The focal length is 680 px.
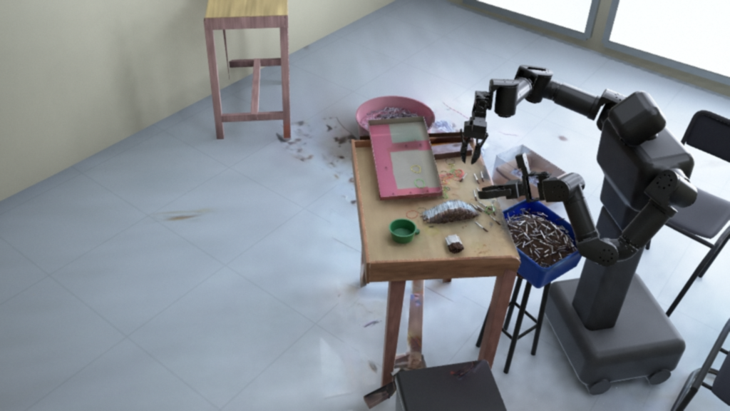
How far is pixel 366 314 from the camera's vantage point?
323.9cm

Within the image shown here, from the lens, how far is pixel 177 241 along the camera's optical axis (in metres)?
3.569

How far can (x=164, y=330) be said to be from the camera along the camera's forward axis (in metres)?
3.105

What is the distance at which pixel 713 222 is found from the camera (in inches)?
120.78

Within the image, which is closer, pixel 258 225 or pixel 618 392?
pixel 618 392

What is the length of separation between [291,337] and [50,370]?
1.031 m

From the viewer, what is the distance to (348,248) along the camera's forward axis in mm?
3587

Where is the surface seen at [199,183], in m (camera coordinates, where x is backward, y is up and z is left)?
(-3.968, 0.131, 0.960)

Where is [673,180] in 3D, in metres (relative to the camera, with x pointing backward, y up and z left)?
(-2.181, 0.079, -0.986)

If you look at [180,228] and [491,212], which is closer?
[491,212]

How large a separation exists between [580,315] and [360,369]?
98.7cm

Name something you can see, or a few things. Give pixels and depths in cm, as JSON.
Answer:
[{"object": "small green plastic tub", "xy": [405, 232], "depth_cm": 248.8}, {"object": "black stool", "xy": [505, 325], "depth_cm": 317.9}, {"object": "black chair", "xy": [723, 384], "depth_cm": 247.8}, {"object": "pink tray", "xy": [399, 140], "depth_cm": 285.9}]

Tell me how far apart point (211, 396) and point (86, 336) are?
675 millimetres

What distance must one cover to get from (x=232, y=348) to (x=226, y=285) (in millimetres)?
393

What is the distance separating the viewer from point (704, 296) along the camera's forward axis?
3.438 meters

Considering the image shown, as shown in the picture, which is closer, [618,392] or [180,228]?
[618,392]

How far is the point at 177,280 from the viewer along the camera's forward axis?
3353mm

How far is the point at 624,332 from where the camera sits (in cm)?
291.4
